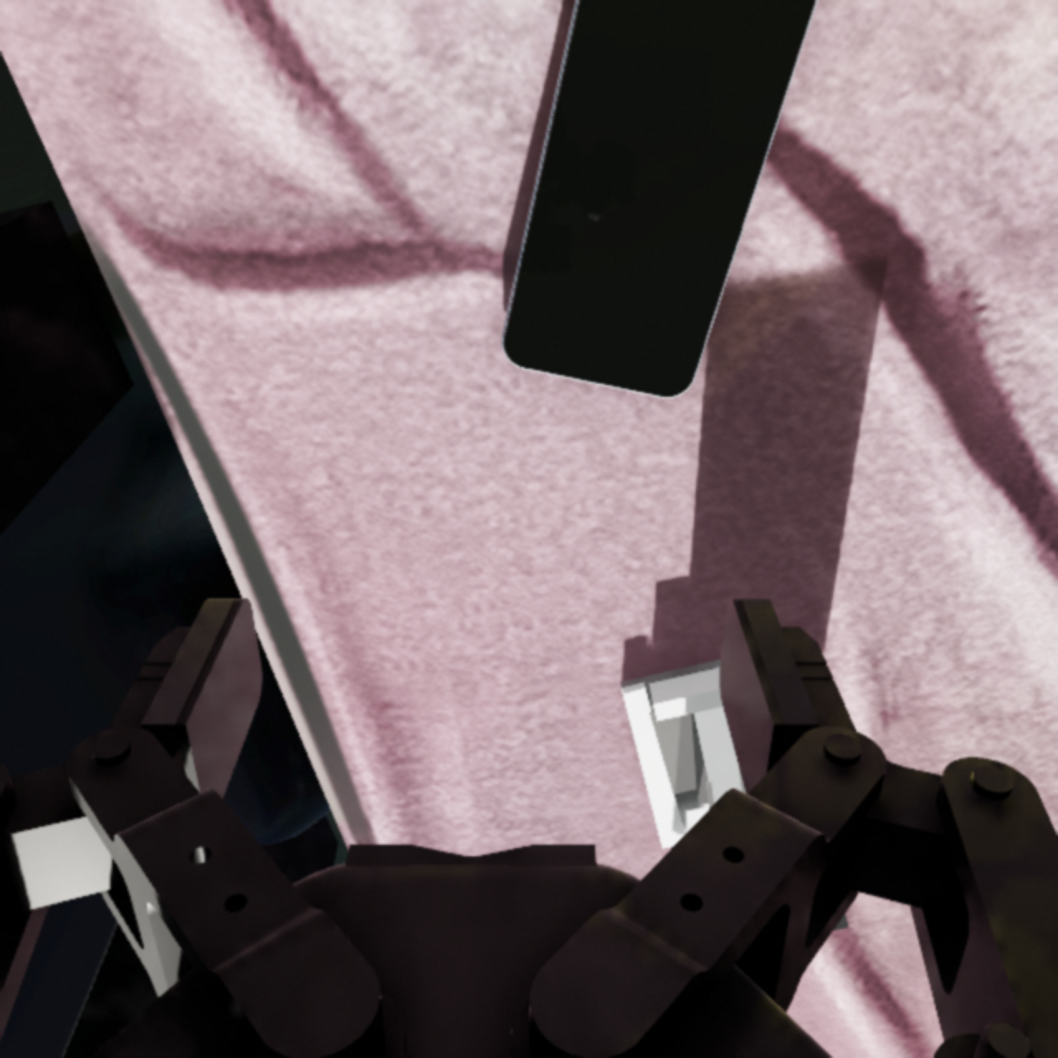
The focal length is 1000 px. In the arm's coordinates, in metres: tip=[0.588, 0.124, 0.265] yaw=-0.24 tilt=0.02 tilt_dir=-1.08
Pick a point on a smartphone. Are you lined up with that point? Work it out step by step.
Smartphone: pixel (681, 129)
Where the gripper would land: (500, 305)
Gap right in the image ~ 0.059 m
Gap up in the image ~ 0.061 m
Image right, in the arm's axes = (cos(yaw), sin(yaw)) = (cos(-0.24), sin(-0.24)) = (0.971, -0.238)
Image up, in the arm's axes = (-sin(yaw), cos(yaw)) = (0.238, 0.971)
Move = gap right * image right + gap up * image up = 0.059 * (0.971, -0.238) + 0.061 * (0.238, 0.971) = (0.072, 0.045) m
New position = tip + move = (0.588, 0.124) + (0.072, 0.045) = (0.660, 0.169) m
Length of the move = sqrt(0.072**2 + 0.045**2) = 0.085 m
Lined up (within 0.02 m)? 0.085 >= 0.02, so no
